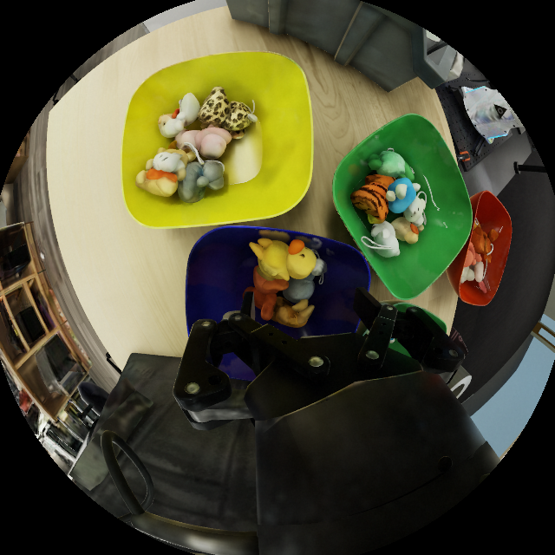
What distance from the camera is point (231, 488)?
0.09 m

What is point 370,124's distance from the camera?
0.21m

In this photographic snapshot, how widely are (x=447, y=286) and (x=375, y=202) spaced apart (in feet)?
0.94

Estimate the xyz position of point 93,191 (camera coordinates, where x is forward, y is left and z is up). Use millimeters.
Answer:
(208, 307, 144)

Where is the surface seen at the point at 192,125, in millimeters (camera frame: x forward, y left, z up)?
(195, 113, 203)

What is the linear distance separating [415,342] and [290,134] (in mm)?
230

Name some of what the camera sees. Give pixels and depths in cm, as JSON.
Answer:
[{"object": "pink plush animal", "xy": [206, 138], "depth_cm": 17.3}, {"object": "grey plush animal", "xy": [214, 179], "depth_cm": 19.7}, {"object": "plush leopard", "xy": [227, 117], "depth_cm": 17.3}, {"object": "green plush turtle", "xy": [397, 168], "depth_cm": 19.1}, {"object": "white plush animal", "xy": [381, 233], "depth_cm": 22.2}, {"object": "yellow plush chick", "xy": [273, 255], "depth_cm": 21.1}]

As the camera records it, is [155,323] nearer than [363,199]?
No

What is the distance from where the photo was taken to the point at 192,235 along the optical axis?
0.25 meters

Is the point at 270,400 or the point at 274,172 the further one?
the point at 274,172

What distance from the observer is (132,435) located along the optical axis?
0.11 m

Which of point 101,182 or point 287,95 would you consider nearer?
point 287,95

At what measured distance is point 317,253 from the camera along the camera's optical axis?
23.1 cm

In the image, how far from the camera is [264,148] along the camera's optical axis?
0.702 feet

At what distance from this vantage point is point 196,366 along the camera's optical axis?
0.247ft

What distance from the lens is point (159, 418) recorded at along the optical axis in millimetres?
142

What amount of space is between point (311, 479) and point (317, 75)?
374 millimetres

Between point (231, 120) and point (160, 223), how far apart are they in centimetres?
14.1
